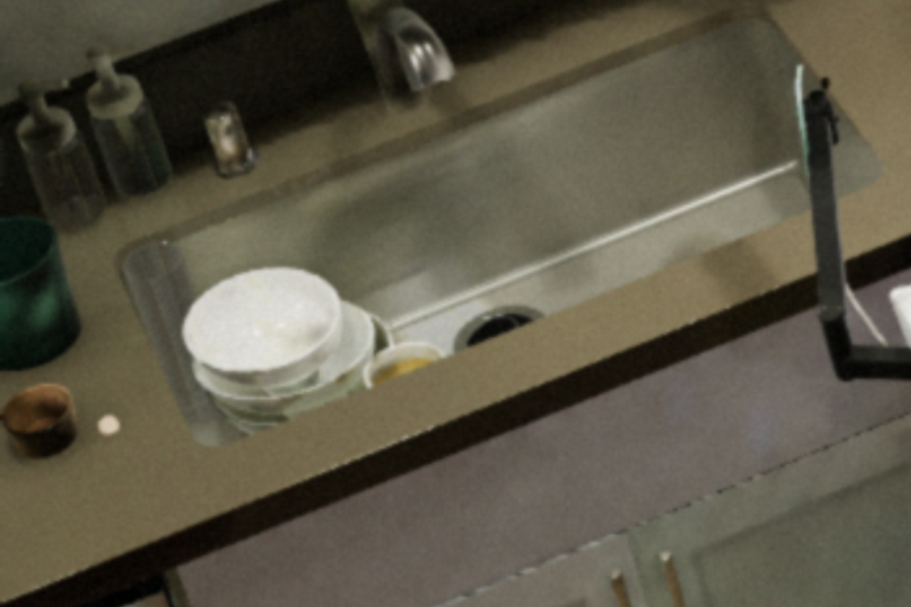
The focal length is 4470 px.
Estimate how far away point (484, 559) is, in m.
4.285
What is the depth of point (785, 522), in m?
4.414
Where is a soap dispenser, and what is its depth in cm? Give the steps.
Location: (55, 177)
Edge pixels: (26, 162), (85, 142)
Apparent size = √((85 − 26)² + (162 − 142)²) = 62 px
Actual size ≈ 6.2 cm
Depth = focal length × actual size ÷ apparent size = 4470 × 6.2 ÷ 62 = 447.0 cm
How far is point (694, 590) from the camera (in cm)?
439.9
